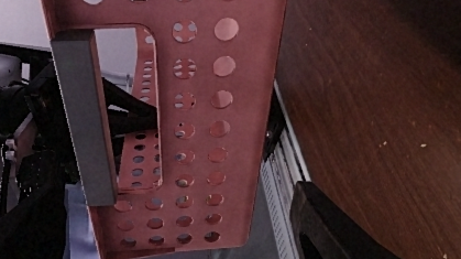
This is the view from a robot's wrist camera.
Could you estimate how far the pink plastic basket at x=251, y=6 is from the fingertips of the gripper?
(A) 11.3cm (B) 4.9cm (C) 7.4cm (D) 3.2cm
(C) 7.4cm
What is the current distance between the fingertips and point x=211, y=30?
(A) 3.5cm (B) 1.9cm (C) 1.0cm (D) 6.5cm
(D) 6.5cm
How much farther forward along the gripper's pointing direction is point x=315, y=95 than the fingertips?
(A) 36.9cm (B) 24.5cm (C) 16.3cm
(A) 36.9cm
